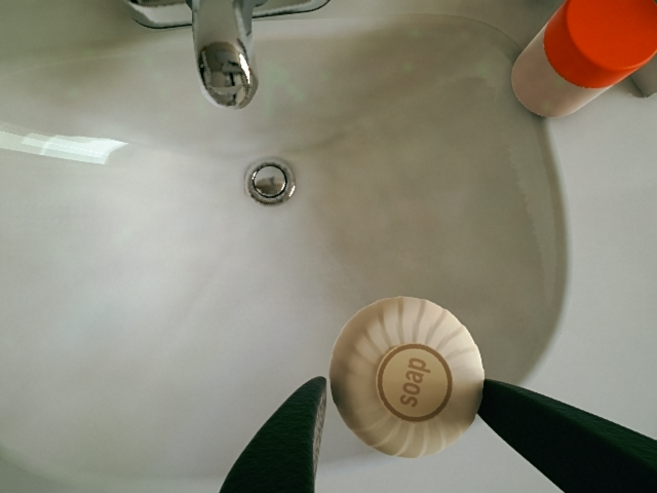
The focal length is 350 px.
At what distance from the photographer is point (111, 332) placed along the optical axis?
277 mm

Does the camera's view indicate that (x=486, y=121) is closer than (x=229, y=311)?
Yes

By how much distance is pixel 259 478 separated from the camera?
71mm

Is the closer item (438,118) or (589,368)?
(589,368)

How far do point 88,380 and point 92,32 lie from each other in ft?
0.80

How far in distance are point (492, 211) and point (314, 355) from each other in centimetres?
18.3

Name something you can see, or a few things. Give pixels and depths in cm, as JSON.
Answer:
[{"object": "cream round soap", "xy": [434, 374], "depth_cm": 12.9}, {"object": "jar", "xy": [550, 90], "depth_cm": 21.2}]

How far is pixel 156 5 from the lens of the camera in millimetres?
222

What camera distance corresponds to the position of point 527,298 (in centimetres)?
24.0

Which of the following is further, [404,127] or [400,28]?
[404,127]

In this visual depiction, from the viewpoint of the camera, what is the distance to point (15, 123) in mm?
261

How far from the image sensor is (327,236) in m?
0.35

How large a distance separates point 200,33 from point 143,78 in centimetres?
13.5

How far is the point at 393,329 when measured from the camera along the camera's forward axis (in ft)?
0.44

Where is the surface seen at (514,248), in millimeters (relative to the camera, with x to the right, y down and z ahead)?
(138, 1, 255)

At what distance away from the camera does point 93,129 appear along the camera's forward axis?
0.30 m

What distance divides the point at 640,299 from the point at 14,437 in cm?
40.2

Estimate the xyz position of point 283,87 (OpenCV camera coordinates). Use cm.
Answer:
(-3.9, -13.8, 30.0)
